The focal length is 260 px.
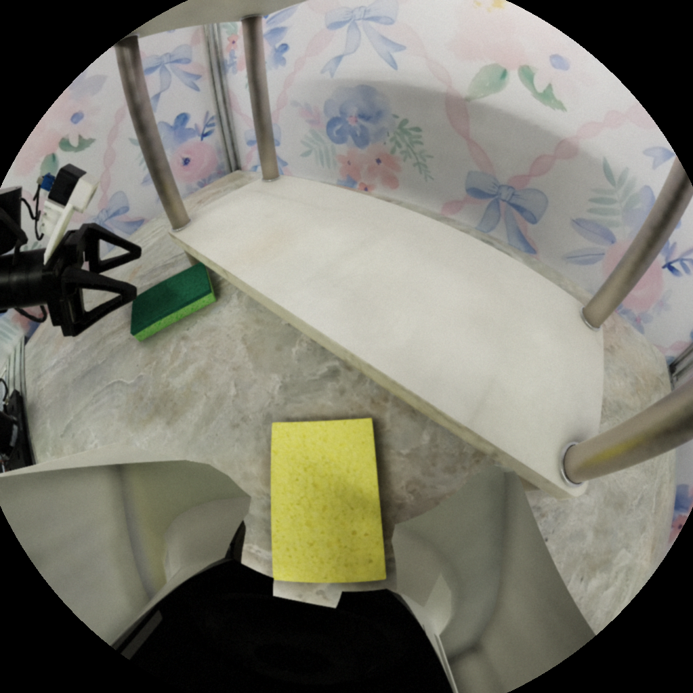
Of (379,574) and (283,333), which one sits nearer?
(379,574)

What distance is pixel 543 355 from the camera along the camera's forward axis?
15.9 cm

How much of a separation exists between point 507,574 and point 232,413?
0.228m

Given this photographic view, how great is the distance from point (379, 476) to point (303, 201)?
0.991ft

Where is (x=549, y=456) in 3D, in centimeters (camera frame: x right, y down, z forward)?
(12.5, 6.8, 11.8)

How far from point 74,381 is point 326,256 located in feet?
1.222

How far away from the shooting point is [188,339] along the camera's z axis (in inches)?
9.93

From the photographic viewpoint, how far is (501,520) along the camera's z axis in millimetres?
13

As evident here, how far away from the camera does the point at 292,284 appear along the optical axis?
0.197m

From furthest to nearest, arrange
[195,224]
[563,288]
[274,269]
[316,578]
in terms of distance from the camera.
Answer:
[563,288], [195,224], [274,269], [316,578]

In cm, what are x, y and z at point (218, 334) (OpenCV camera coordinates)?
(-13.6, -1.3, 25.6)

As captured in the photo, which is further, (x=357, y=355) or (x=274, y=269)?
(x=274, y=269)

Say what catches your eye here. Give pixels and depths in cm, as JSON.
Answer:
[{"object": "dark green cleaning sponge", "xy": [154, 317], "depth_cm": 24.5}]

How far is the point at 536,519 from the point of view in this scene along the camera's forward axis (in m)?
0.147

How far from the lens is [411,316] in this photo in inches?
7.03

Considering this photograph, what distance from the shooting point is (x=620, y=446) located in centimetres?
7.1

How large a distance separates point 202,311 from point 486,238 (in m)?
0.429

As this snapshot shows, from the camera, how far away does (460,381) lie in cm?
15.0
